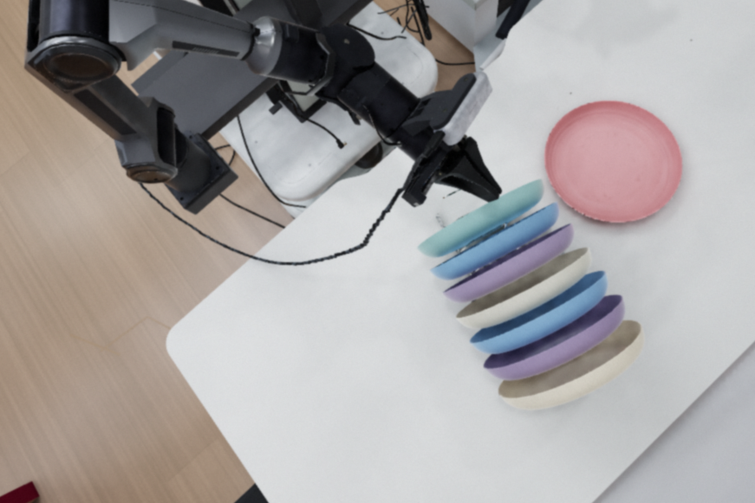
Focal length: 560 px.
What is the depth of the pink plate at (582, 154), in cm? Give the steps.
Actual span ≈ 19.8 cm
Opposite edges: (613, 100), (613, 222)
Span in pixels = 222 - 100 = 122 px
Depth = focal length × actual span / span in pixels = 560 × 19.8 / 122 = 90.9 cm
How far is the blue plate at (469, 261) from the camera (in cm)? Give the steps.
Actual span ≈ 17.9 cm
Opposite edges: (437, 277), (559, 212)
Span in pixels = √((559 - 437)² + (277 - 212)²) = 138 px
Depth = focal length × actual span / span in pixels = 560 × 17.9 / 138 = 72.6 cm
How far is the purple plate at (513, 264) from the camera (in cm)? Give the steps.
Actual span ≈ 17.9 cm
Opposite edges: (450, 300), (574, 233)
Span in pixels = √((574 - 450)² + (300 - 233)²) = 141 px
Depth = focal length × actual span / span in pixels = 560 × 17.9 / 141 = 71.1 cm
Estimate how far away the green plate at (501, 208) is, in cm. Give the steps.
Actual span ≈ 18.4 cm
Opposite edges: (422, 253), (544, 187)
Span in pixels = √((544 - 422)² + (253 - 187)²) = 139 px
Depth = focal length × actual span / span in pixels = 560 × 18.4 / 139 = 74.1 cm
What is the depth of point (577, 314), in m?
0.66
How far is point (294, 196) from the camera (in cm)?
129.8
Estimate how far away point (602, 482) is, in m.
0.76
